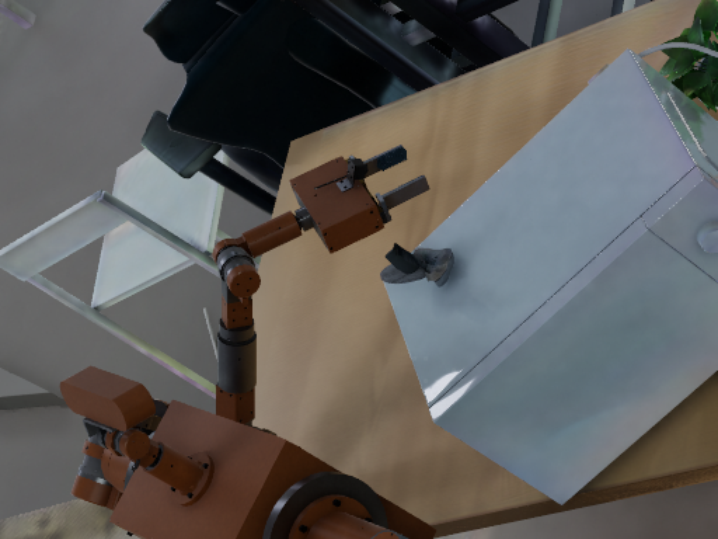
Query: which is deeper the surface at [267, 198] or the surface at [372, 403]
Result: the surface at [267, 198]
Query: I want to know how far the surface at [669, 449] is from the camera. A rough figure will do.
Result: 3.0 metres
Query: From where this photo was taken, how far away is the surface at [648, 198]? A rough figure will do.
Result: 2.8 metres
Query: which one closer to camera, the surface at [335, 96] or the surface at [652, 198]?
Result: the surface at [652, 198]
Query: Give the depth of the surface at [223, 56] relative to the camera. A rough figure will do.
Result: 3.9 metres
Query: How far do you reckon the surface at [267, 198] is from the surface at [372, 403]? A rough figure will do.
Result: 1.2 metres
